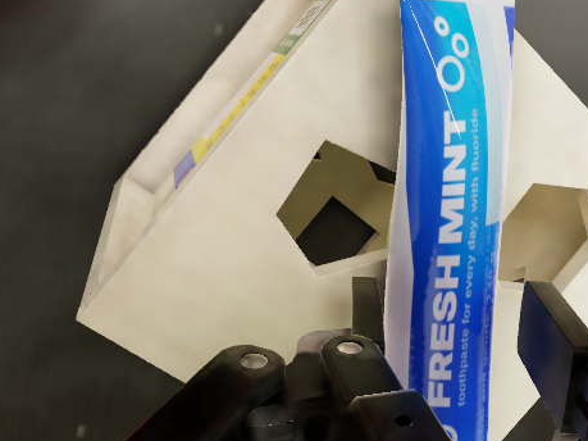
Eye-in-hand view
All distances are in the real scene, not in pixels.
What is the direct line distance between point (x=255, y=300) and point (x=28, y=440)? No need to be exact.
0.22 meters

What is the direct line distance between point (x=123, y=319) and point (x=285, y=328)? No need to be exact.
0.05 meters

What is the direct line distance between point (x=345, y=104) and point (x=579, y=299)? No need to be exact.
0.11 meters

